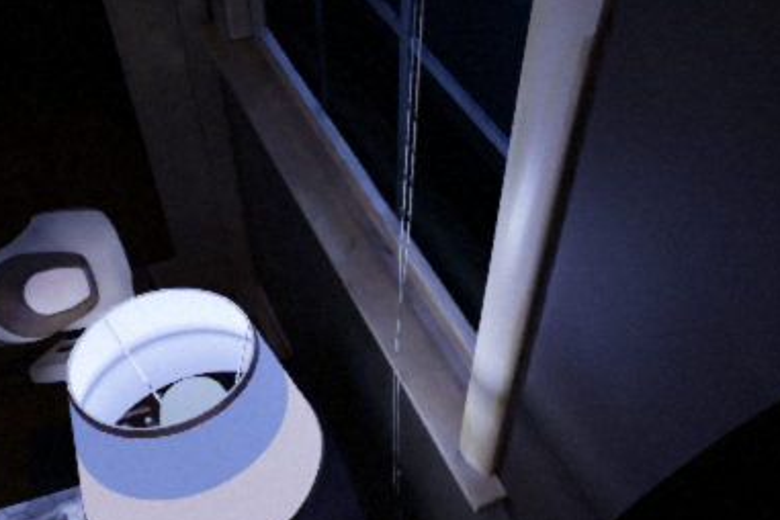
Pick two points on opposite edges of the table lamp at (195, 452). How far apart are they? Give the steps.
Physical span ≈ 20.9 cm
Endpoints: (78, 468), (323, 435)
Apparent span = √((323 − 78)² + (468 − 435)²) = 247 px
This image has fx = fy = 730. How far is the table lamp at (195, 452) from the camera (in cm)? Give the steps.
Depth = focal length × physical span ÷ apparent span = 730 × 20.9 ÷ 247 = 61.8 cm
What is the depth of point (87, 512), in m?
0.648
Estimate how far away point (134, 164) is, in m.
1.547
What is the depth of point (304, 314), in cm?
151.7
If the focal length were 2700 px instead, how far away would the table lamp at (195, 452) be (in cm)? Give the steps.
Depth = focal length × physical span ÷ apparent span = 2700 × 20.9 ÷ 247 = 228.5 cm
